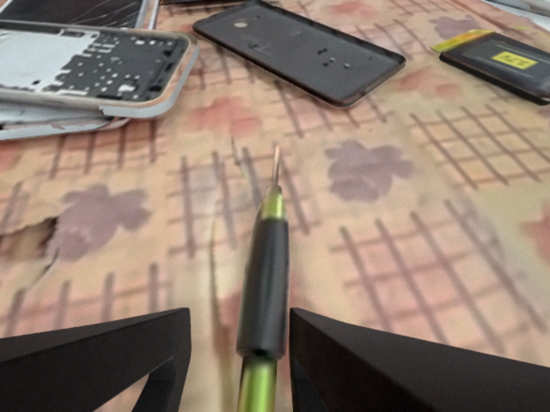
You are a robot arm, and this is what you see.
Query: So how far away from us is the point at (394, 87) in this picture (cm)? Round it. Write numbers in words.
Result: Seventeen centimetres
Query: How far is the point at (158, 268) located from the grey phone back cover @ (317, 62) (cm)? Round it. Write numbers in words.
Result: Fifteen centimetres
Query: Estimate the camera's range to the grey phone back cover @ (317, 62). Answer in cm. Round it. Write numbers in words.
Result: Eighteen centimetres
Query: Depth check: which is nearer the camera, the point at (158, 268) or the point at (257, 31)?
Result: The point at (158, 268)
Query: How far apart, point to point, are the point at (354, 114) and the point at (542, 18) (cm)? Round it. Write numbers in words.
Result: Nineteen centimetres
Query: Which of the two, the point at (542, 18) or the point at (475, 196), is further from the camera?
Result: The point at (542, 18)
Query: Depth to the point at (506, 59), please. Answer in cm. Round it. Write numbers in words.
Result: Eighteen centimetres
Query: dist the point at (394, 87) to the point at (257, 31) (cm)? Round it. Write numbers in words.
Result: Ten centimetres
